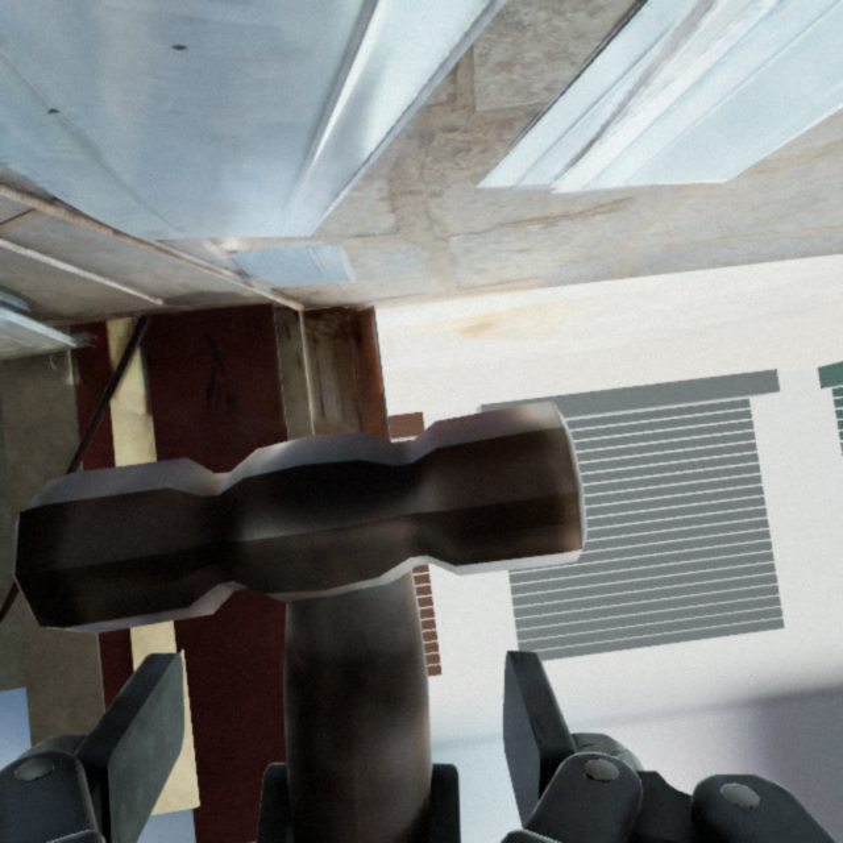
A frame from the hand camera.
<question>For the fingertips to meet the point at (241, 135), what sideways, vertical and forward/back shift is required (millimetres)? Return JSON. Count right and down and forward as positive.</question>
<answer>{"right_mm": -91, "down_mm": -190, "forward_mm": 346}</answer>
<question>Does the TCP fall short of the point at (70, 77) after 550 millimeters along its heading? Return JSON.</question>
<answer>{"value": false}</answer>
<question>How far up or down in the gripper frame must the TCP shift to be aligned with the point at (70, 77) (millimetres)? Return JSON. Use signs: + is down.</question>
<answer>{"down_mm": -189}</answer>
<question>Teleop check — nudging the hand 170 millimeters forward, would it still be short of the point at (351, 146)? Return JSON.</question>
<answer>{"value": true}</answer>
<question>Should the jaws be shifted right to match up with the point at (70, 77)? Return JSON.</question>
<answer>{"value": false}</answer>
